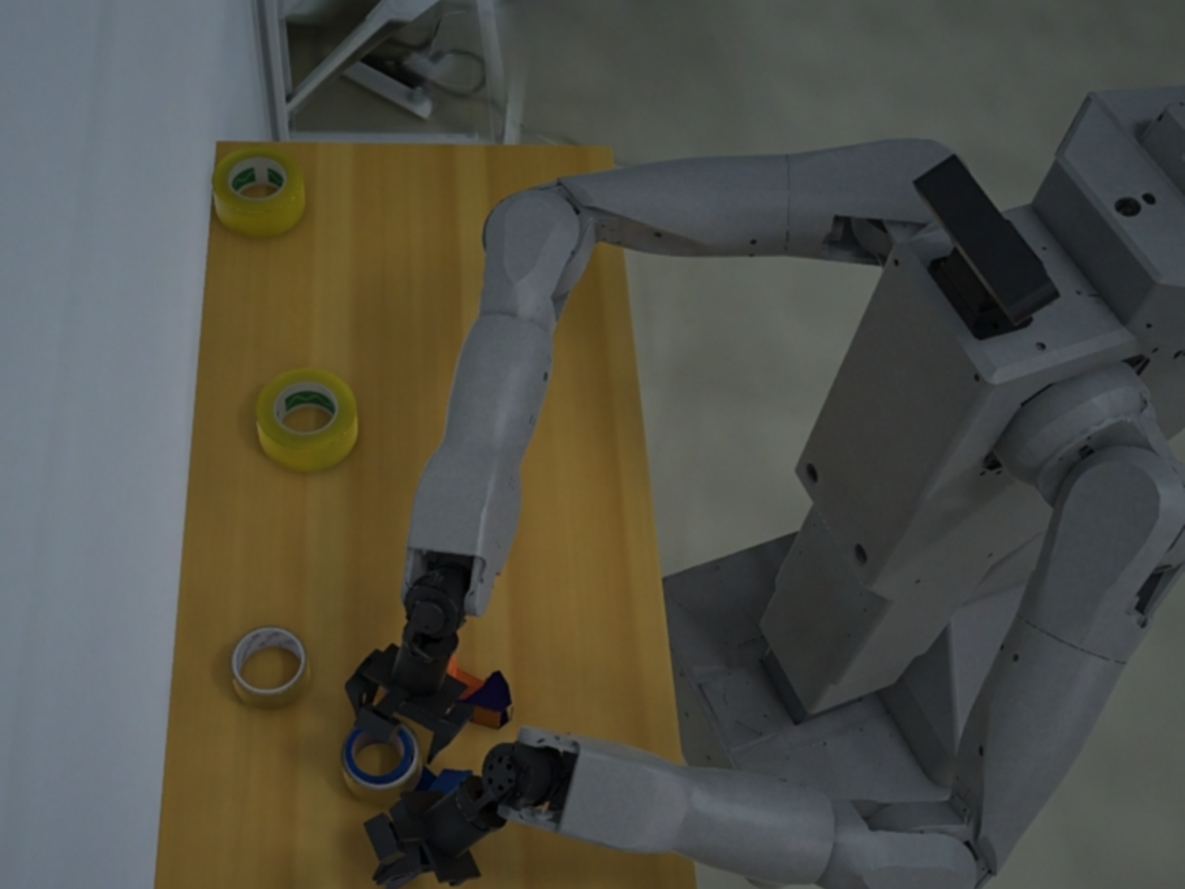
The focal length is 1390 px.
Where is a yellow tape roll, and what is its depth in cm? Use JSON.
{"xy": [306, 451], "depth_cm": 176.2}
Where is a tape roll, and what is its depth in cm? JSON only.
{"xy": [378, 791], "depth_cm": 154.3}
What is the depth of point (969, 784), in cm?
143.5
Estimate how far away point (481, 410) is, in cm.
149.4
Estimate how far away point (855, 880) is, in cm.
139.5
